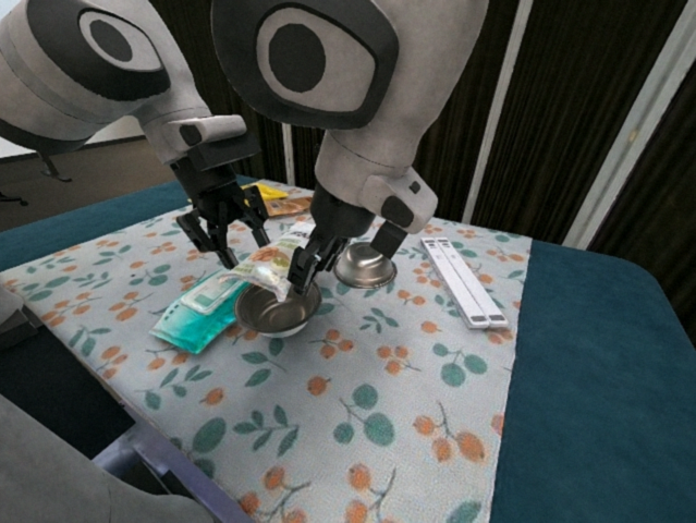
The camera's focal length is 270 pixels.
<question>Along the viewing direction, how far away is the point at column 32, row 228?
(A) 27.3 inches
(B) 13.1 inches</question>
<answer>A</answer>
<question>Is the camera closer to the point at column 623, row 263 than to the point at column 256, row 517?
(A) Yes
(B) No</question>
<answer>B</answer>
<question>By what amount is the point at column 187, row 28 deeper than the white long box at column 441, row 260?
(A) 20.4 inches
(B) 14.3 inches</question>
<answer>A</answer>
<question>Let me know the depth of the point at column 327, row 201.
(A) 20.6 inches
(B) 10.7 inches
(C) 5.5 inches</question>
<answer>B</answer>
